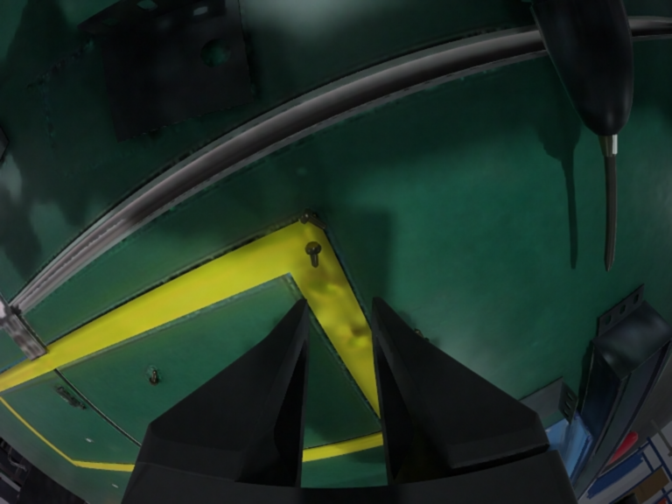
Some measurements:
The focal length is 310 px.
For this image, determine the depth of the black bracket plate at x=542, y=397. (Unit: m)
0.198 m.
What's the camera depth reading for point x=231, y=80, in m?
0.096 m.
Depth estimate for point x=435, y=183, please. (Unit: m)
0.121 m.
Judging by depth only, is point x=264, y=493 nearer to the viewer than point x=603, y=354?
Yes.
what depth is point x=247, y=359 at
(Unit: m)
0.066 m.
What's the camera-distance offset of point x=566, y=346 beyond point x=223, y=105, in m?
0.075 m.
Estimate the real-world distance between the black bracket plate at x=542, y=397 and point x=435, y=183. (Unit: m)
0.212 m.
